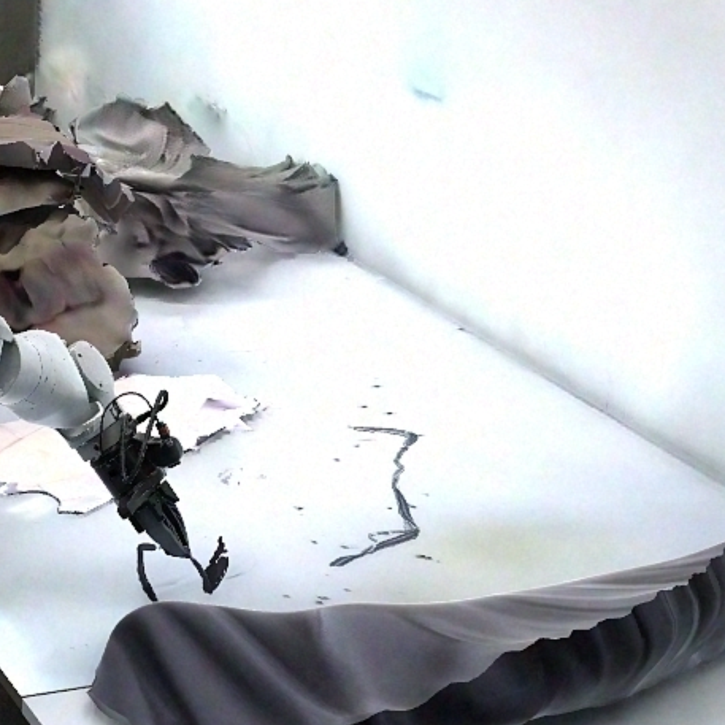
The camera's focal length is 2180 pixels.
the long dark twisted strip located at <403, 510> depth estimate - 3.11 m
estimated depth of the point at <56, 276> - 3.50 m
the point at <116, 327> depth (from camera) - 3.56 m
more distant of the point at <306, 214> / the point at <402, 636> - The point at <306, 214>
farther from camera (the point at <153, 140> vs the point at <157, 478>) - The point at <153, 140>
